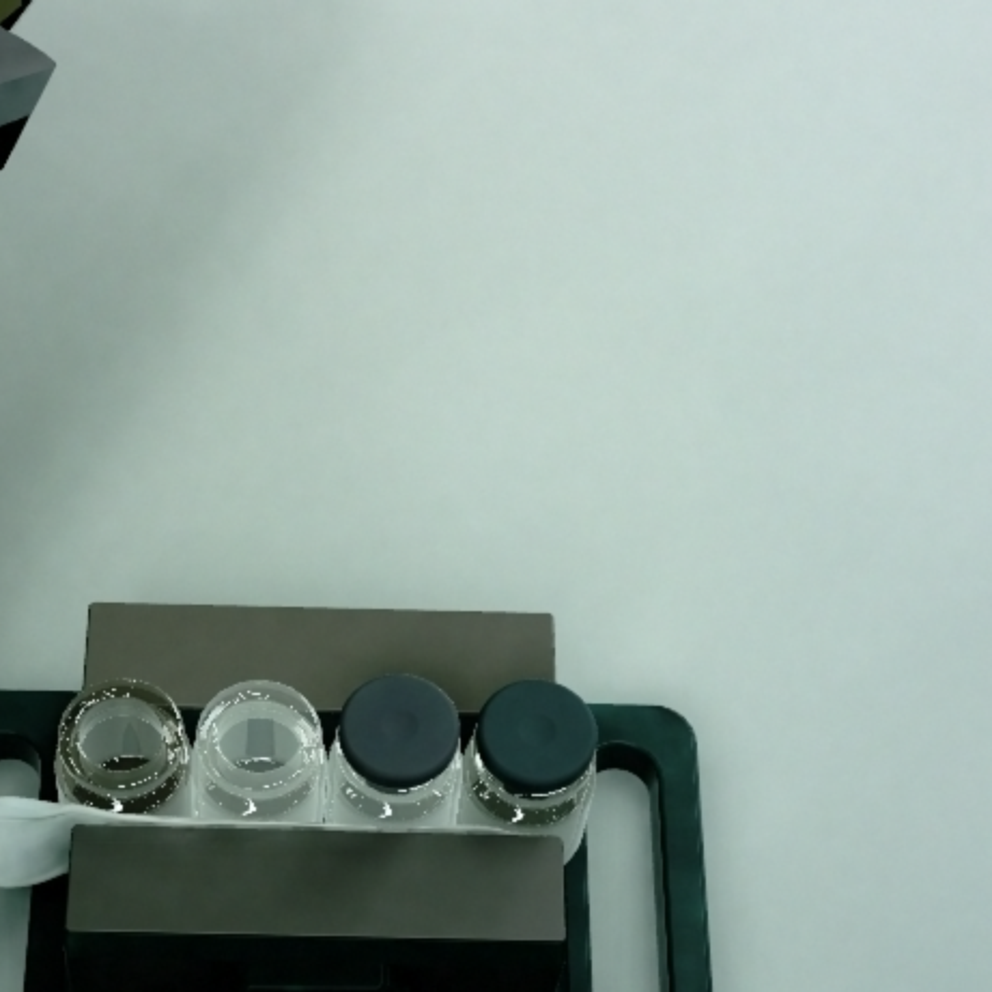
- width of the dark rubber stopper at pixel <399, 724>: 19mm.
